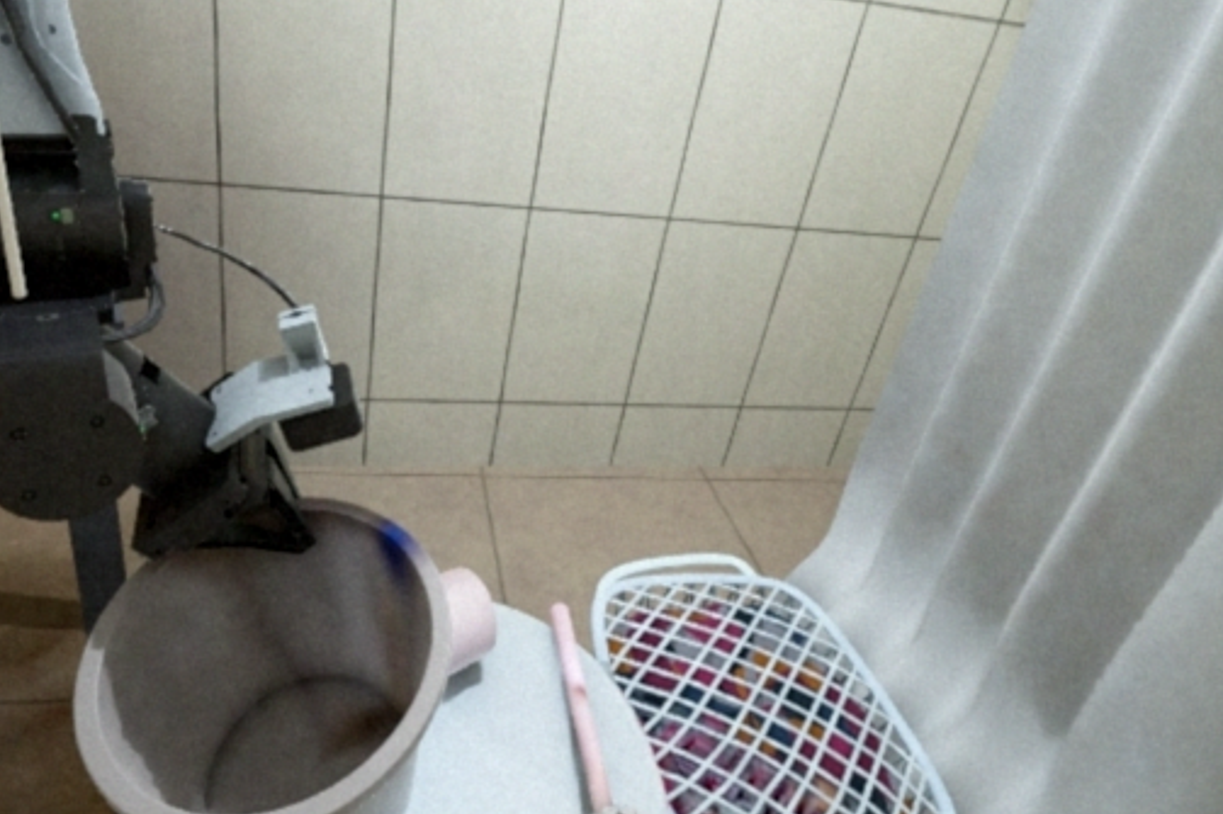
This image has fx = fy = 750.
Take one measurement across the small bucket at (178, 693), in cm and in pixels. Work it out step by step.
Actual span: about 18.1 cm
Opposite edges: (92, 632), (423, 736)
Span in the image = sqrt((423 - 92)^2 + (736 - 632)^2) = 347 px
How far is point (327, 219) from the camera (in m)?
1.470
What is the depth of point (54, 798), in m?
1.011
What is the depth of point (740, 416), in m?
1.873
